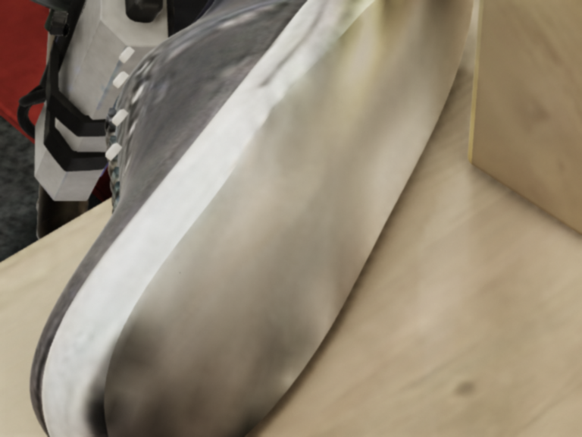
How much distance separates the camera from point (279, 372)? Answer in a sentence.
I'd say 19.4 inches.
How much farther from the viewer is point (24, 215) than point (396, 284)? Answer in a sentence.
Point (24, 215) sits 52.2 inches further back.
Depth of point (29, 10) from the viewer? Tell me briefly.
Close to 82.7 inches.
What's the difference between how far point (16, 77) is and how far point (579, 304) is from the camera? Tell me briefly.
Roughly 58.4 inches.
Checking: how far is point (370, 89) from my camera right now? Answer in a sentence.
It's roughly 20.5 inches from the lens.
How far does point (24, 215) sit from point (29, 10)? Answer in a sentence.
The distance is about 13.4 inches.
